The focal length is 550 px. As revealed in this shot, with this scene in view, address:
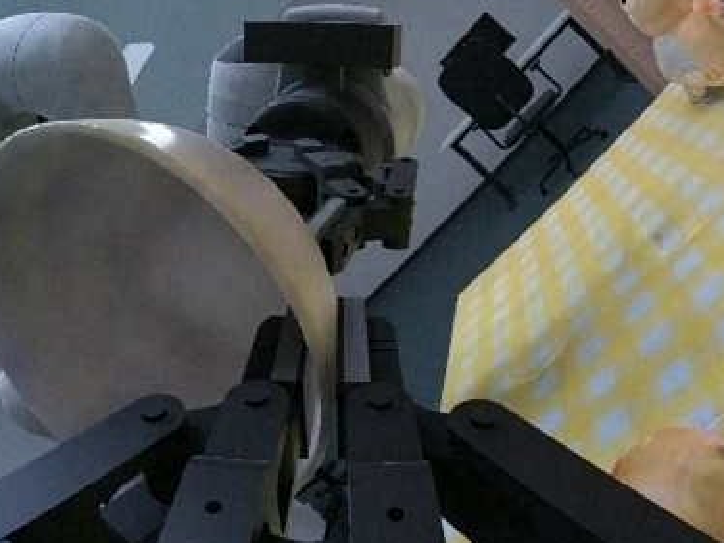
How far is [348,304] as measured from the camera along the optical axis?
132mm

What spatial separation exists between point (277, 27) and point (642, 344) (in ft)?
1.129

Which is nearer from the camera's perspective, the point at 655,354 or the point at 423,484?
the point at 423,484

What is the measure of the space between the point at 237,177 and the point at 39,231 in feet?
0.288

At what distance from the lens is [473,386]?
0.599m

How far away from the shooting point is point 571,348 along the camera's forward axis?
1.560 ft

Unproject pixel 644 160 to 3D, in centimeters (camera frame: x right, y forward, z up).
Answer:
(36.0, 61.9, 13.4)

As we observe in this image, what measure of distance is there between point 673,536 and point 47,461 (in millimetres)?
99

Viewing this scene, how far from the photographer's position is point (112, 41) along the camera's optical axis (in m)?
0.468

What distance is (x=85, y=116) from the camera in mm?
448

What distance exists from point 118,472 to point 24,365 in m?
0.102

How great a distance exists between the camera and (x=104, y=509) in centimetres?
9.3

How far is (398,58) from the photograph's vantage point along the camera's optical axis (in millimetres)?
294

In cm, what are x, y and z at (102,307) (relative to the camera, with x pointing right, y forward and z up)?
(-9.1, 17.8, -1.4)

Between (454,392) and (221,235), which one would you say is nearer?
(221,235)

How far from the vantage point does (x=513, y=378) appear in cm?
53.0
